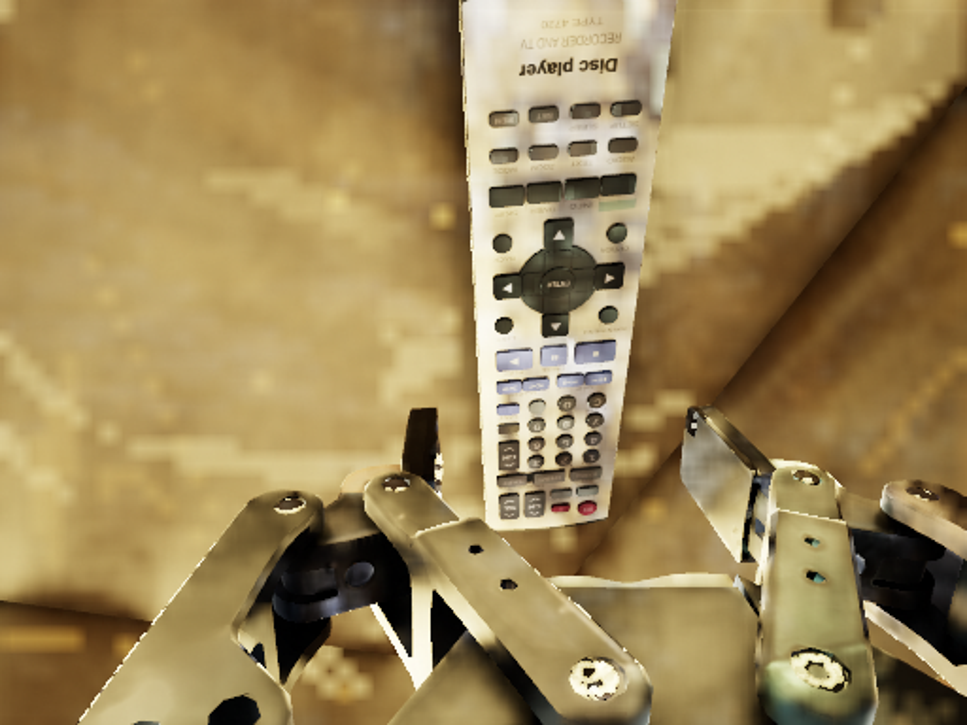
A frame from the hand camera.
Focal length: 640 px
Does the extended centerline of the gripper come within 0.04m of point x=393, y=219?
No.
Which way is point x=913, y=206, left or right of the gripper jaws?
Right.
Sideways distance, fingertips to point x=87, y=461? Roughly is fine.
0.16m left.
